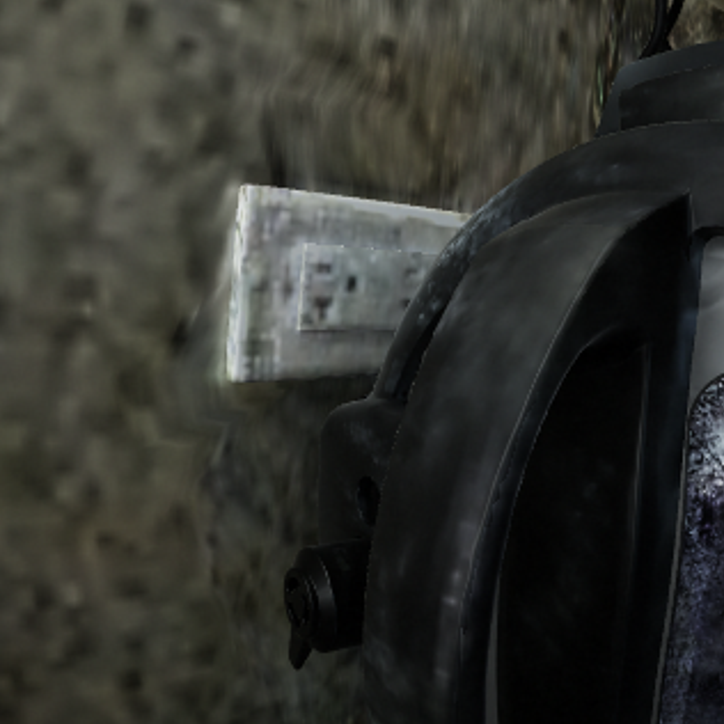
Query: How far is the spot at pixel (578, 179) to the spot at pixel (601, 340) (millimeters)? Leave out the unit.
Result: 47
Query: whats closer to the camera the spot at pixel (546, 674) or the spot at pixel (436, 677)
Result: spot at pixel (436, 677)
Query: What depth does the camera see the spot at pixel (578, 179) at (millimeters)? Leave out the unit.
Result: 145
